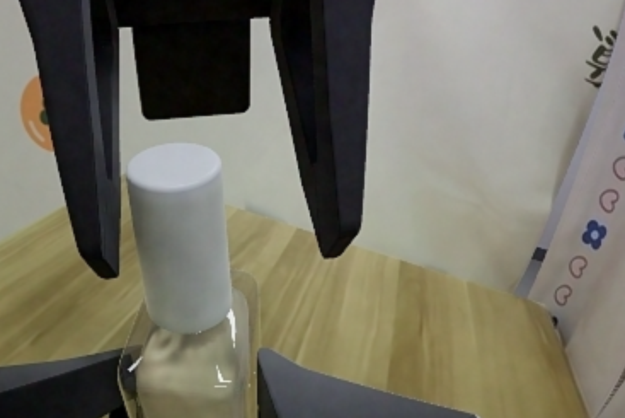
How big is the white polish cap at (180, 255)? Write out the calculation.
Real size: about 3.2 cm
Edges: (171, 143), (187, 334)
Size in the image = sqrt((187 - 171)^2 + (334 - 143)^2) = 192 px
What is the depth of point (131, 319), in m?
0.43
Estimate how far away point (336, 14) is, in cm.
7.6
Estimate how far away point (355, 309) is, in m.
0.53
